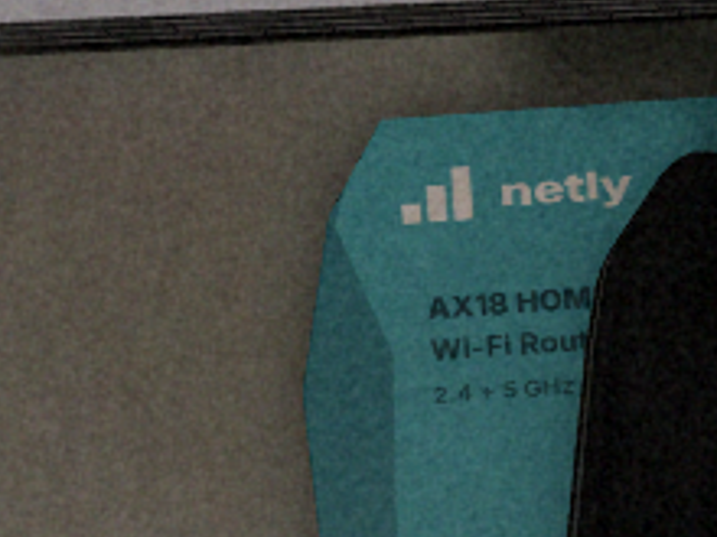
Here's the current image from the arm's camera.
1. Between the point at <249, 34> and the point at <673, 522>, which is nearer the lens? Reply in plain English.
It looks like the point at <249, 34> is nearer.
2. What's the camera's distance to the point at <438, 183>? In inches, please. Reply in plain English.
About 34.5 inches.
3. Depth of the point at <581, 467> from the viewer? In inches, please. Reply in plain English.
That's 32.1 inches.
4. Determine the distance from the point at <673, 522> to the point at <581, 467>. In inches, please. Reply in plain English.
1.5 inches or so.
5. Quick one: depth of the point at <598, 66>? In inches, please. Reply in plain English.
Close to 35.8 inches.
